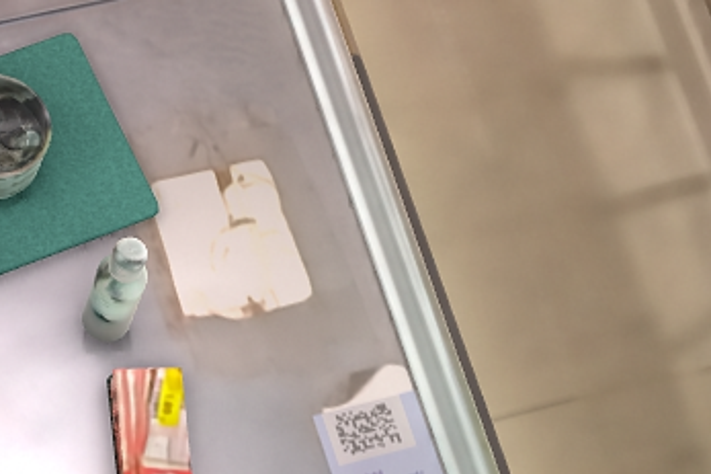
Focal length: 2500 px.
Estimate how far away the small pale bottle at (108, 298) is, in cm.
178.6
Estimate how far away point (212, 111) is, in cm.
188.0
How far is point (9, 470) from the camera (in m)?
1.761
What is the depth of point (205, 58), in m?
1.894
